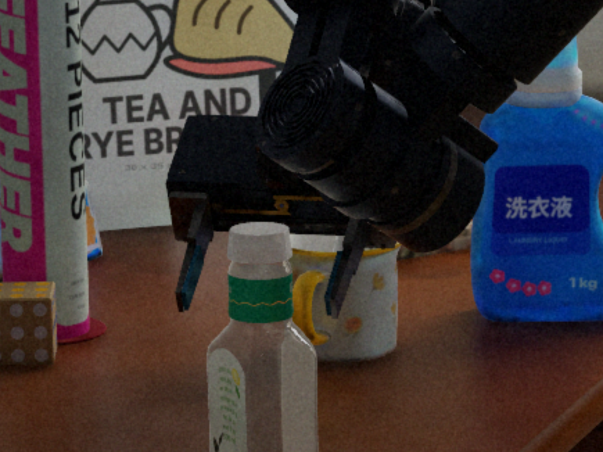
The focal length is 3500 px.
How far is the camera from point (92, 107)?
3132 millimetres

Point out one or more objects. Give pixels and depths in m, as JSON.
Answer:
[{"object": "clear bottle", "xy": [276, 388], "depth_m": 2.254}, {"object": "patterned beige block", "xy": [14, 336], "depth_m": 2.715}, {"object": "blue detergent jug", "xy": [519, 248], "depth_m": 2.812}]

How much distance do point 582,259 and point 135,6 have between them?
0.54 m

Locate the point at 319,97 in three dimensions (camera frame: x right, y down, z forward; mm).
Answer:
(11, -78, 2126)

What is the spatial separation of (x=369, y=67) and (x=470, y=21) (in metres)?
0.34

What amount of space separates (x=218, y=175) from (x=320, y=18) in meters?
0.20

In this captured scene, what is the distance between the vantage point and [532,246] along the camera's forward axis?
9.222ft

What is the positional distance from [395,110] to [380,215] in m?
0.07

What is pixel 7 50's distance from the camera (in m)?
2.74

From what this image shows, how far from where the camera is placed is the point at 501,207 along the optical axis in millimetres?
2805

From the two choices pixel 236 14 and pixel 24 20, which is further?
pixel 236 14

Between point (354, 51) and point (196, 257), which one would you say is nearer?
point (354, 51)

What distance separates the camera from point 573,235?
9.209 feet

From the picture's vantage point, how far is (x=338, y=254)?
89.74 inches

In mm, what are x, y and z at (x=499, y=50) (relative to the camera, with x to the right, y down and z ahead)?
(120, -106, 2119)

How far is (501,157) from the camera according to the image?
9.176 feet

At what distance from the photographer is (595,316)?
281.7 cm

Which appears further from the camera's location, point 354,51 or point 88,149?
point 88,149
